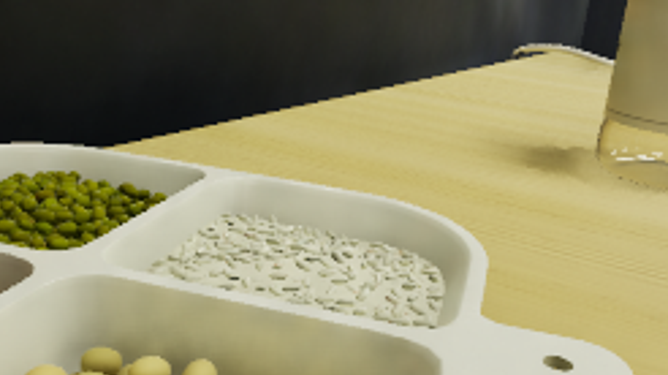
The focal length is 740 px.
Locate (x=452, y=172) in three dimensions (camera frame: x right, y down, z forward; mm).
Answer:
(54, -6, 339)

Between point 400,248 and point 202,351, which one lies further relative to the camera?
point 400,248

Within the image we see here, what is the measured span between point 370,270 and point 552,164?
0.717 ft

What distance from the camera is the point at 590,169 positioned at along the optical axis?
369 millimetres

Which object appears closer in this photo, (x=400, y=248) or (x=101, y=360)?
(x=101, y=360)

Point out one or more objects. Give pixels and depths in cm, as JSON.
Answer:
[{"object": "rice", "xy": [234, 232], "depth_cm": 20.3}]

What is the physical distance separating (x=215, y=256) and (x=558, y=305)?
0.321 ft

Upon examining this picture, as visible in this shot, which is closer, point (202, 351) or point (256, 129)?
point (202, 351)

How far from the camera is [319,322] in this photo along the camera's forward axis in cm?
13.6

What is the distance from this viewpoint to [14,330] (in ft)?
0.430

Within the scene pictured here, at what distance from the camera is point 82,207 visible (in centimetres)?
19.4

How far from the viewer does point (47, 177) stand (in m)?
0.219

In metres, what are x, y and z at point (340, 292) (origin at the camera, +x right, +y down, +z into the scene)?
(0.002, 0.024, 0.169)

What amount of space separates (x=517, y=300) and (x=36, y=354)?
0.426 ft

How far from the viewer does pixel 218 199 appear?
213 mm

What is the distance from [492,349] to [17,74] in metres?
0.267

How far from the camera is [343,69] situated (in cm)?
58.4

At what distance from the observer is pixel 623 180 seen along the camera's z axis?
0.354 m
